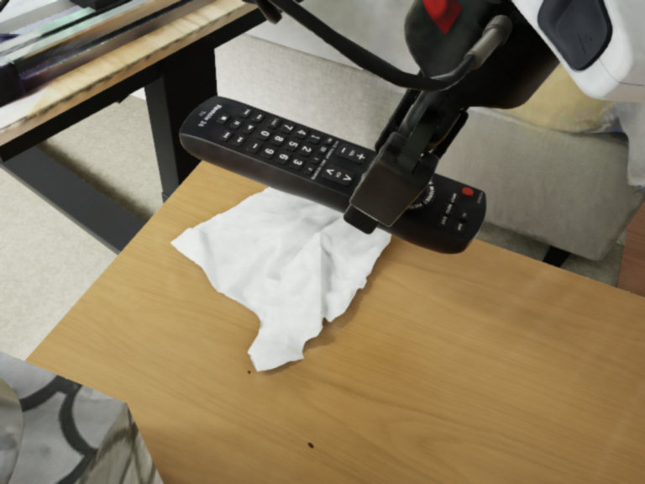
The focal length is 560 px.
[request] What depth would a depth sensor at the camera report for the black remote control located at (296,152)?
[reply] 37.9 cm
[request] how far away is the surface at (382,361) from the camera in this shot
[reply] 39.6 cm
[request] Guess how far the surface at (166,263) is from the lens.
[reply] 43.9 cm
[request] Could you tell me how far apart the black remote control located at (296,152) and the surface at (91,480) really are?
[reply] 23.3 cm
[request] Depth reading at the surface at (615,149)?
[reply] 111.9 cm
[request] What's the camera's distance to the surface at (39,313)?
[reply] 125.6 cm
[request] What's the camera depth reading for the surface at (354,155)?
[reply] 38.0 cm
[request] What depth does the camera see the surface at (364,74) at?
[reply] 123.5 cm
